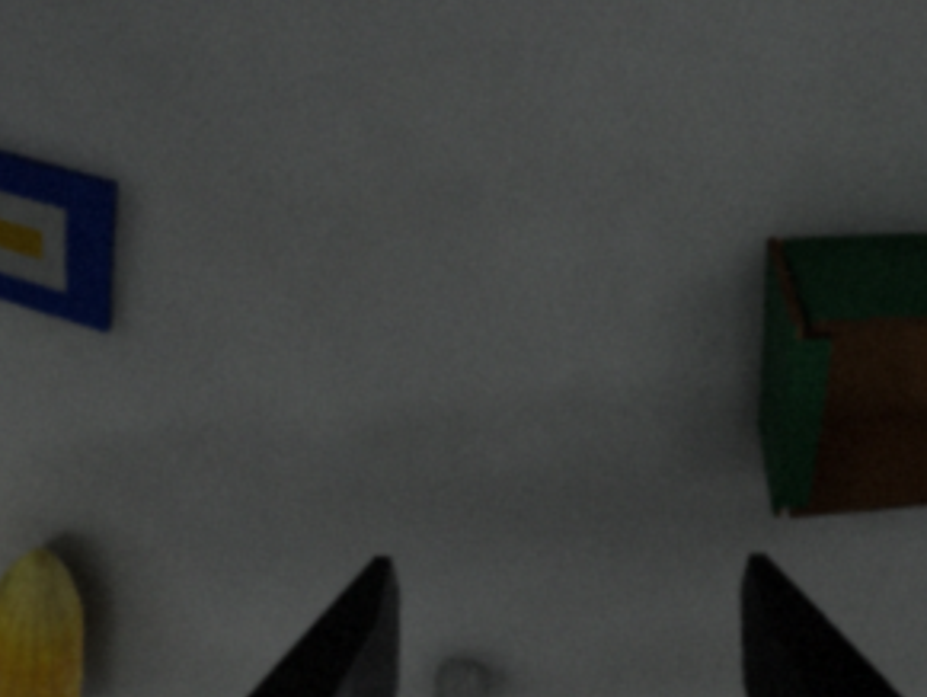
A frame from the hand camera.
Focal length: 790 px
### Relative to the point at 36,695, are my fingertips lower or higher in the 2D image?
In the 2D image, the fingertips appear higher than the point at 36,695.

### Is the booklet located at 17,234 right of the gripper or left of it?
Left, that's it.

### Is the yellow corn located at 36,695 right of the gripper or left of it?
Left, that's it.

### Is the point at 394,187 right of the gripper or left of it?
Left, that's it.

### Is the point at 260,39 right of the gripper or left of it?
Left, that's it.

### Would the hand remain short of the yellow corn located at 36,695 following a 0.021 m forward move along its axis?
yes

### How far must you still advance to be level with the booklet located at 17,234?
About 8.1 cm, forward only.

